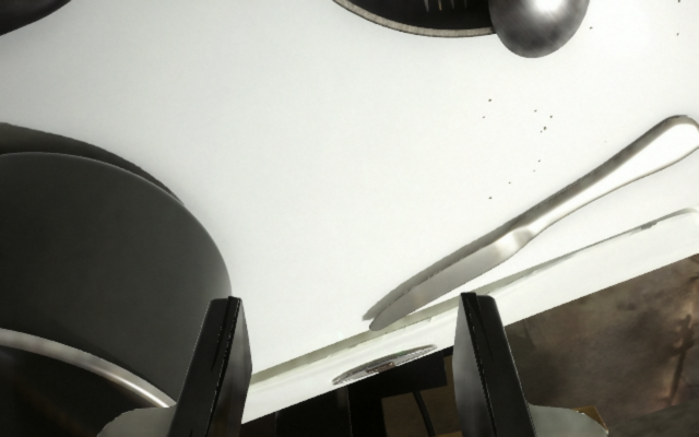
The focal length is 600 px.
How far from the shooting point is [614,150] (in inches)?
13.36

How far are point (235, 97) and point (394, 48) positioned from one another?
0.083 m

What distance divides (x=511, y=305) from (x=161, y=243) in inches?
11.26

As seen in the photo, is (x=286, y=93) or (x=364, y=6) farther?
(x=286, y=93)

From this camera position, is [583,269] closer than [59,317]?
No

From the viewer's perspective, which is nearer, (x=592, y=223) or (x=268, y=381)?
(x=592, y=223)

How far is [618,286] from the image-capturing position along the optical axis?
168.0 cm

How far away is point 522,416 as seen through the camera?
0.315ft

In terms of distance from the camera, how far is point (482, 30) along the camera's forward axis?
25.7 centimetres

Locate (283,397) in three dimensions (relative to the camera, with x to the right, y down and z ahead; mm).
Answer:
(-57, 154, 519)

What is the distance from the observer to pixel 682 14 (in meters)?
0.298

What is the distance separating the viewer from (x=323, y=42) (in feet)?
0.952

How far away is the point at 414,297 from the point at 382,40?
165 millimetres

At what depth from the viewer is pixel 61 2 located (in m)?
0.223

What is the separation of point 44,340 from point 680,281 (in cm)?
181.5

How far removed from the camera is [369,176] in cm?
33.5

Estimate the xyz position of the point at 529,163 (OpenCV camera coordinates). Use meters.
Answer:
(0.102, -0.031, 0.340)
